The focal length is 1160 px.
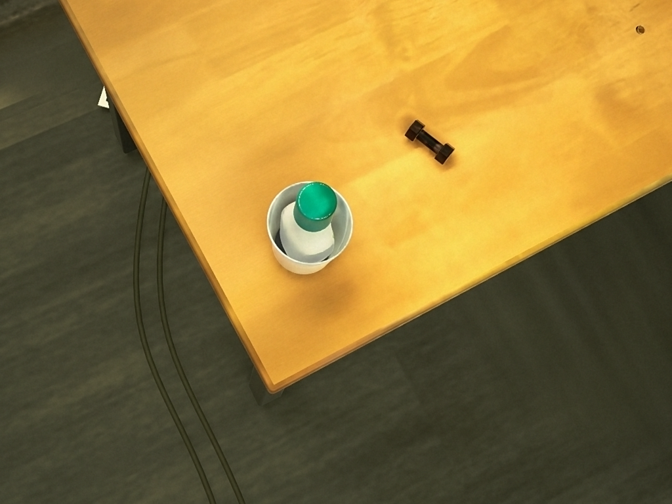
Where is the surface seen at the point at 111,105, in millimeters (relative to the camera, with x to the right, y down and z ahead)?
(-332, -216, 1708)

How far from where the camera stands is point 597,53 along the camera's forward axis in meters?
1.203

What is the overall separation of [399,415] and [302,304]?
2.535 feet

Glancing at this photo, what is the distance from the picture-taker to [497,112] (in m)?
1.174

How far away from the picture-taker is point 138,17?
1157 mm

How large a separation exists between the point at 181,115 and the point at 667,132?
0.496 metres

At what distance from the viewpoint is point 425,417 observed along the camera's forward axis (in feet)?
6.032

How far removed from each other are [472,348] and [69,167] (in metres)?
0.716

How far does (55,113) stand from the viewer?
1.895 m

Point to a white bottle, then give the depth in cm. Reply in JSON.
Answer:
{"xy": [296, 228], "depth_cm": 102.0}

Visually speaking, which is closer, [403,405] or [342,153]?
[342,153]

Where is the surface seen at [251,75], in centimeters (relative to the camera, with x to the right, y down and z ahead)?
(-8.4, -17.6, 115.5)

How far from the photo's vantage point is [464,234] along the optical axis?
1138 mm

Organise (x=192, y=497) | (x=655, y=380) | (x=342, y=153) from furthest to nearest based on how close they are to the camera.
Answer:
(x=655, y=380) > (x=192, y=497) > (x=342, y=153)

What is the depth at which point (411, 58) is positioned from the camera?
3.866ft

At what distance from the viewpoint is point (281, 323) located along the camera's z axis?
3.598 feet

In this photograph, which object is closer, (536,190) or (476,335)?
(536,190)

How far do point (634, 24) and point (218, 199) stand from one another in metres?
0.477
